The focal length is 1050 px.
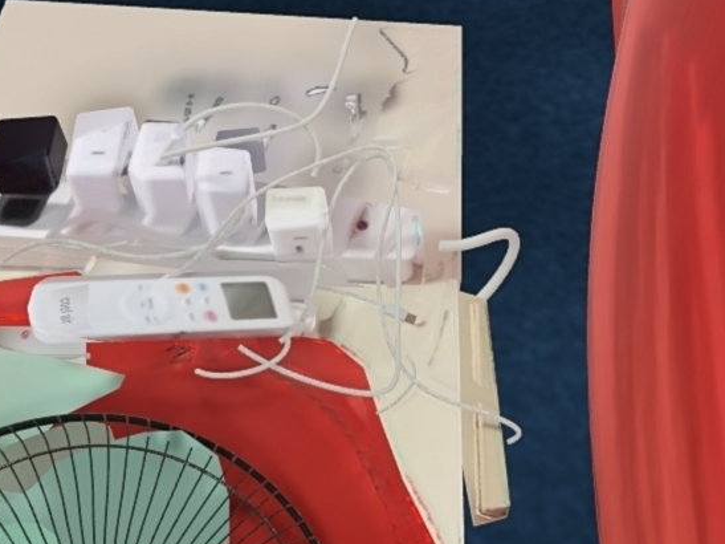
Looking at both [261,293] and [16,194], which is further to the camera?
[16,194]

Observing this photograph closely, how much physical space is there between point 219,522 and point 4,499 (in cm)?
11.1

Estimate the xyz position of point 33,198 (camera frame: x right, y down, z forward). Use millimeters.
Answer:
(-228, -51, 728)

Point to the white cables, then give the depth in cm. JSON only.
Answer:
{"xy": [97, 248], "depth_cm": 65.9}

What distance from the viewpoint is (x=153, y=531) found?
21.72 inches

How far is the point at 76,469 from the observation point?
0.544m

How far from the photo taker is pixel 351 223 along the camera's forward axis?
697 millimetres

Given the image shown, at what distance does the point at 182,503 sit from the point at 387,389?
14.5 centimetres

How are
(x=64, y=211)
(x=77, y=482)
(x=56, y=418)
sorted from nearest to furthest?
1. (x=77, y=482)
2. (x=56, y=418)
3. (x=64, y=211)

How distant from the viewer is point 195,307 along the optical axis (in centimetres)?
64.8

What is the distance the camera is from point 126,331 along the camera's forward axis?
645 mm

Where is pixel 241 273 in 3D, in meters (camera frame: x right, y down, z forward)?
(-0.077, 0.001, 0.661)

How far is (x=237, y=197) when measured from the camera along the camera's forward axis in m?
0.658

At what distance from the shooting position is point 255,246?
689mm

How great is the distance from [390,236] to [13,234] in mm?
255

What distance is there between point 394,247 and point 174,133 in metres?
0.163

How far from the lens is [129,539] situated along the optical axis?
546 millimetres

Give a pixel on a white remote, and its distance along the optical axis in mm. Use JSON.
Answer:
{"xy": [137, 319], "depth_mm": 643}

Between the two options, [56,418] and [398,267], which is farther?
[398,267]
